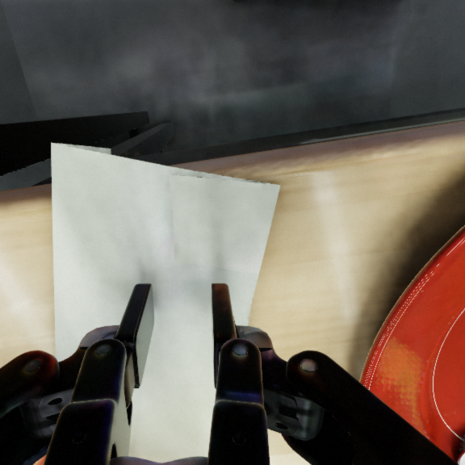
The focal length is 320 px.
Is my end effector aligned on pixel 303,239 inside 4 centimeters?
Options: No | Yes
No
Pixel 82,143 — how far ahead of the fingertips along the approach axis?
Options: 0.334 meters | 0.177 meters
0.334 meters
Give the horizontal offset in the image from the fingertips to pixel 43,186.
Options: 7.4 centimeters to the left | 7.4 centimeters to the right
7.4 centimeters to the left
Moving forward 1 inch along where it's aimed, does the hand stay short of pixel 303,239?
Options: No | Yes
No
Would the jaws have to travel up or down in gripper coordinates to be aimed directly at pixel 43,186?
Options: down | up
up
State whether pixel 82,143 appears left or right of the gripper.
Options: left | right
left
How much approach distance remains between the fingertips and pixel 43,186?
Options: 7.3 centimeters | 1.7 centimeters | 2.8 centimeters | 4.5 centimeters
4.5 centimeters
